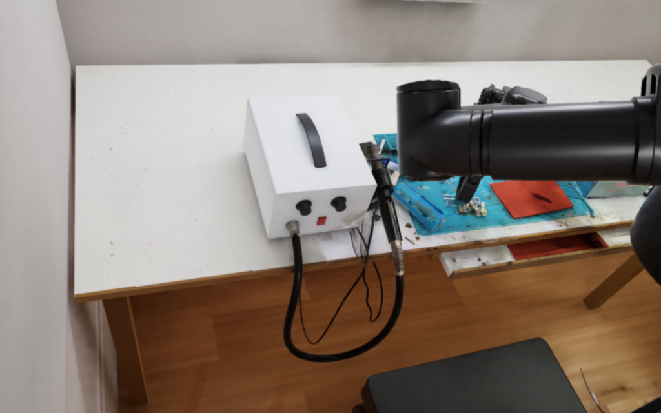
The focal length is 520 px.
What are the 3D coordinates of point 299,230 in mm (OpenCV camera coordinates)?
(-56, 43, 929)

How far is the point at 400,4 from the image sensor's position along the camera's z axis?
1.299m

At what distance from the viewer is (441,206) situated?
1111 millimetres

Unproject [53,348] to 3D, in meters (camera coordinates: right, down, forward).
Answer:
(-0.368, 0.188, 0.688)

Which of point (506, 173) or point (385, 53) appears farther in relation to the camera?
point (385, 53)

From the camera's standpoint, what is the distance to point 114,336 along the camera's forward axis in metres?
1.134

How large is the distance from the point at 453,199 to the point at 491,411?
0.614 meters

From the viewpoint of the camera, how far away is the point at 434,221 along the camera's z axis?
103.3 cm

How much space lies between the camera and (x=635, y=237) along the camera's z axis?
74.9 centimetres

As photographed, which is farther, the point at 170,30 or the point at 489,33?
the point at 489,33

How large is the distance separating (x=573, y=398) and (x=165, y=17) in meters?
1.426

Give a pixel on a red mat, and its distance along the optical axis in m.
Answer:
(537,196), 1.182 m

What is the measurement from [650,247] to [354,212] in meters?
0.476

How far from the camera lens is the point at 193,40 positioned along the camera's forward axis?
121.4 cm

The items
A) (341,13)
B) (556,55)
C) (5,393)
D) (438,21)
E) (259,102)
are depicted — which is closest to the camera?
(5,393)

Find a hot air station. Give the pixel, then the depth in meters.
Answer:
[290,176], 0.891 meters

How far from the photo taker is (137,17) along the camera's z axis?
1.131 meters

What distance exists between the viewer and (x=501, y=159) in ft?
1.817

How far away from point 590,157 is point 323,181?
0.467 meters

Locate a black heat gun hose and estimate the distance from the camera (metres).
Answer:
(396, 255), 0.924 metres
